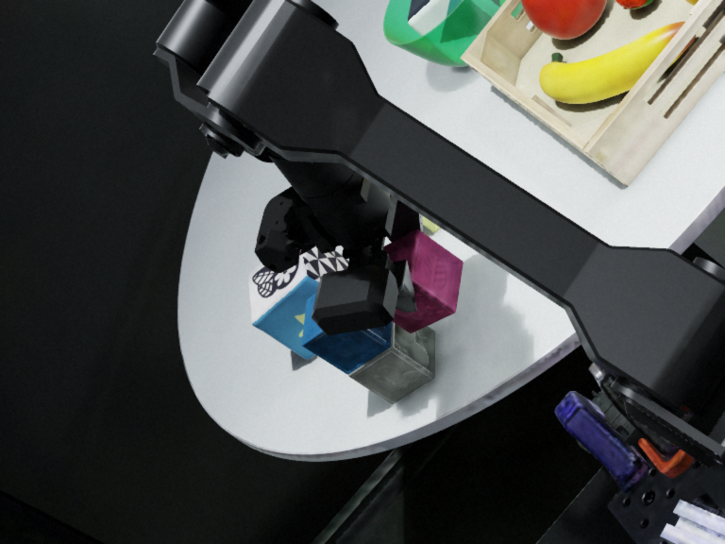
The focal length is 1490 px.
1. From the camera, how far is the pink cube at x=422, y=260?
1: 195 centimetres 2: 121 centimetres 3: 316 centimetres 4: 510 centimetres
2
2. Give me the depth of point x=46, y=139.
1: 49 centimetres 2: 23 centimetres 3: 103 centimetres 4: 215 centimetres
4
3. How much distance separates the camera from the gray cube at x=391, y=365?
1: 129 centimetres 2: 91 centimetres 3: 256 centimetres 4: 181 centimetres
1
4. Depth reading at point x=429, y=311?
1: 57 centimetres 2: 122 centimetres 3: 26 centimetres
2
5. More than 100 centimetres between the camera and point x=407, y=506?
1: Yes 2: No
1
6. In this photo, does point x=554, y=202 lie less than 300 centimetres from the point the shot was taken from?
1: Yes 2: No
1
